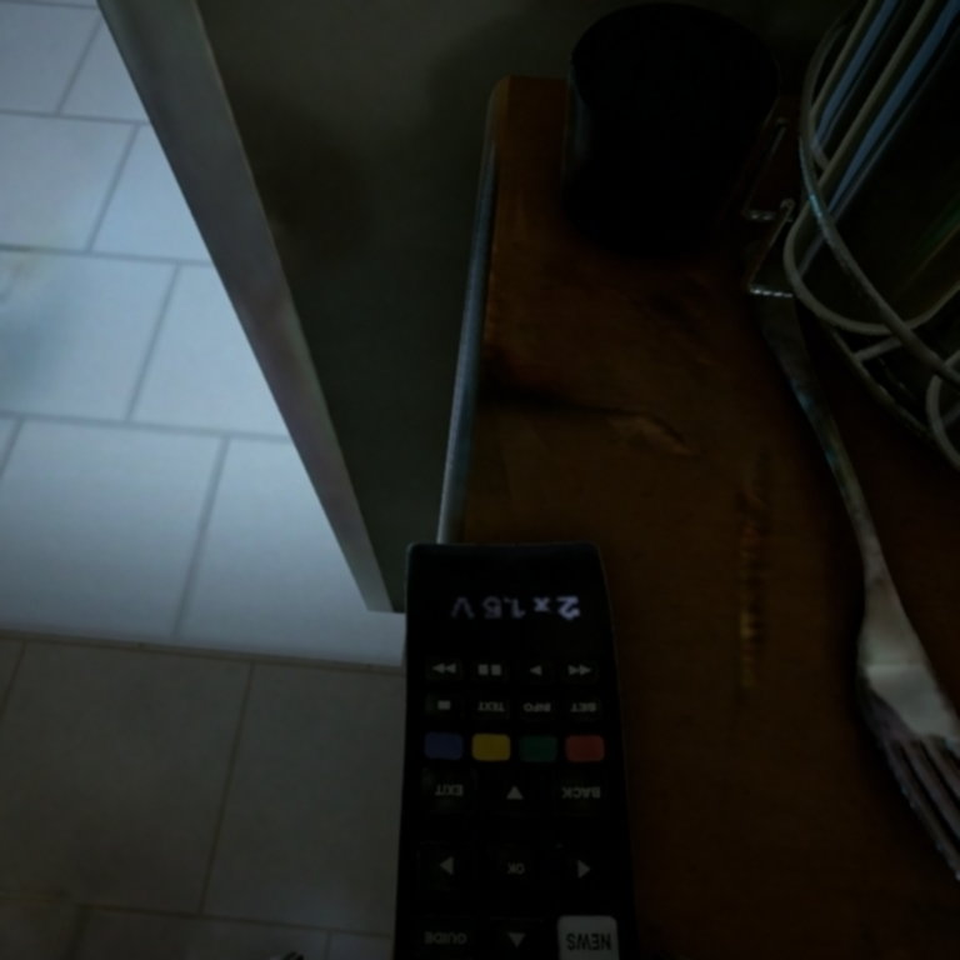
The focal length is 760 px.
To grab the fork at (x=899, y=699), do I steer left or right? Hmm, right.
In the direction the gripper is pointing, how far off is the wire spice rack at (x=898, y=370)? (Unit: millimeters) About 99 mm, forward only.
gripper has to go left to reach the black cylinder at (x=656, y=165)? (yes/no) no
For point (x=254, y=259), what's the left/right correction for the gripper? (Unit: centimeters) Probably 12 cm left.
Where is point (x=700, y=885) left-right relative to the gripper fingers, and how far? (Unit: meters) 0.05 m right or so.
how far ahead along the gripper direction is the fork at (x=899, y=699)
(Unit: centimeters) 4 cm along the approach axis.
